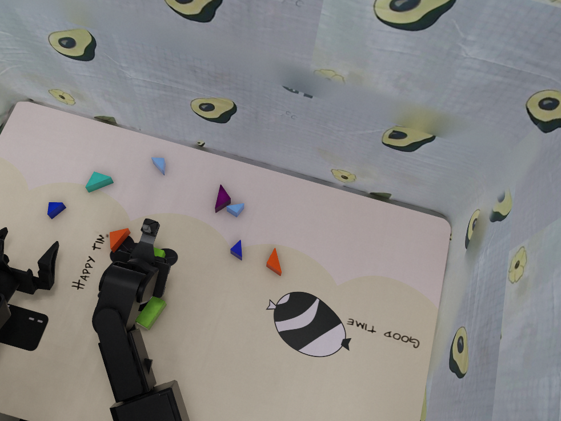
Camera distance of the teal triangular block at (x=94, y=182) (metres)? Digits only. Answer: 1.190
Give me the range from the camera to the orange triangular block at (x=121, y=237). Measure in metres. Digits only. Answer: 1.156
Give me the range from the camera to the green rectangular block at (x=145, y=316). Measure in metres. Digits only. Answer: 1.101
